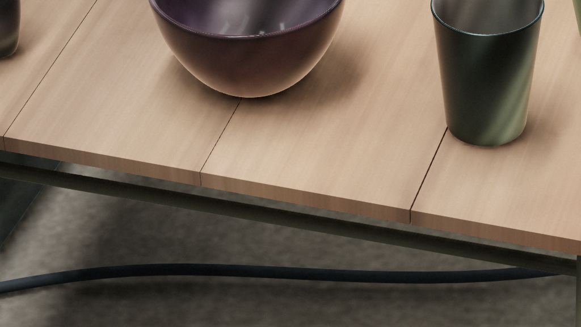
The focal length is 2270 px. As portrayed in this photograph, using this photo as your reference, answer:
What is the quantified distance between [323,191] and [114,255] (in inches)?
27.42

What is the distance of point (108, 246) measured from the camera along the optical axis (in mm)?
2192

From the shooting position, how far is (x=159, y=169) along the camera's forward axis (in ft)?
5.082

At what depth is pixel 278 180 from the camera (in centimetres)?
152.7

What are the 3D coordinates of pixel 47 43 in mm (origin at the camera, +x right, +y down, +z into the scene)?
(-178, -88, 1669)

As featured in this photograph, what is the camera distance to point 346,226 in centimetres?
161.8

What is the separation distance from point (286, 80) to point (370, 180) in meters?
0.105

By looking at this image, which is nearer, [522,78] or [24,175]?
[522,78]

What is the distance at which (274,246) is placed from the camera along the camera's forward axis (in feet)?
7.158

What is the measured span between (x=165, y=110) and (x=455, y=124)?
0.207m

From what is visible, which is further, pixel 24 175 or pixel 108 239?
pixel 108 239

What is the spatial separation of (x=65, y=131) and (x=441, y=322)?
60.7 cm

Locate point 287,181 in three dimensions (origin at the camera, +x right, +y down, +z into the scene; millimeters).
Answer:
(-2, 12, 1525)

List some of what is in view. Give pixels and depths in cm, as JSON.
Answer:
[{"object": "dark cup", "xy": [472, 30], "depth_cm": 155.5}]

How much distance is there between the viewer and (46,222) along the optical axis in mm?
2225

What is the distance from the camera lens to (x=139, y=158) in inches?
61.14

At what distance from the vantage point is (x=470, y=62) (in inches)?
58.87

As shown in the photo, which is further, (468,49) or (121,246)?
(121,246)
